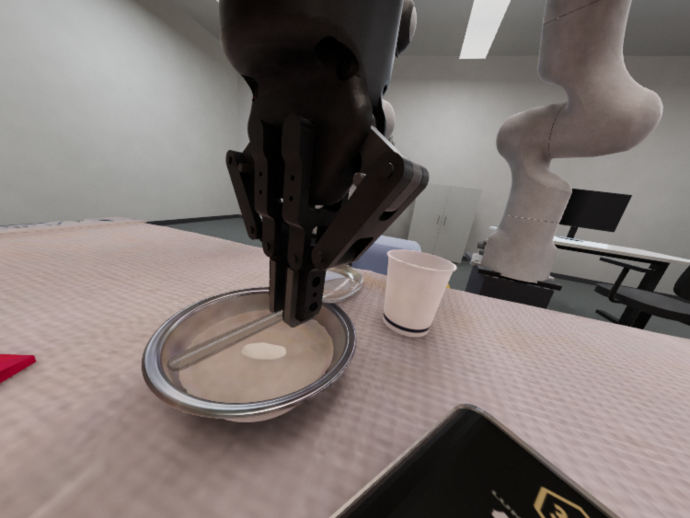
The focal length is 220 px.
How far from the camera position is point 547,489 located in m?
0.08

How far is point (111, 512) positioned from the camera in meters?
0.10

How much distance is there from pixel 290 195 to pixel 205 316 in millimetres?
142

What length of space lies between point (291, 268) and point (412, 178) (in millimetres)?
76

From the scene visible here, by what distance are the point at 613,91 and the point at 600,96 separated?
0.053ft

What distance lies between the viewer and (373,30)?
7.7 cm

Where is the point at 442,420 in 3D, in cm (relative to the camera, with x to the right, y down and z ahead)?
(5.2, 8.7, 11.8)

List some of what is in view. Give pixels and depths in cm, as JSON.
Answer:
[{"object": "white paper cup", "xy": [406, 301], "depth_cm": 23.7}, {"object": "spoon", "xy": [199, 353], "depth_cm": 9.9}]

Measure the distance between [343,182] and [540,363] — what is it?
0.29m

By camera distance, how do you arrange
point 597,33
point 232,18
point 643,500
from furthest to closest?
point 597,33, point 643,500, point 232,18

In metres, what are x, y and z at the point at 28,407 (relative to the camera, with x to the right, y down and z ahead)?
(-0.189, 0.088, 0.132)

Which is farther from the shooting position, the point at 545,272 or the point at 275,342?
the point at 545,272

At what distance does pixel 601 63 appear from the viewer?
0.37 m

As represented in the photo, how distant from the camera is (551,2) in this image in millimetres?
377

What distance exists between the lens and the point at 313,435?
0.452 ft

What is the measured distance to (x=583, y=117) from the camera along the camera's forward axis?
408mm

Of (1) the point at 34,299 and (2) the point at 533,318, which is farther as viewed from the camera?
(2) the point at 533,318

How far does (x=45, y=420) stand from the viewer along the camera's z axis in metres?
0.13
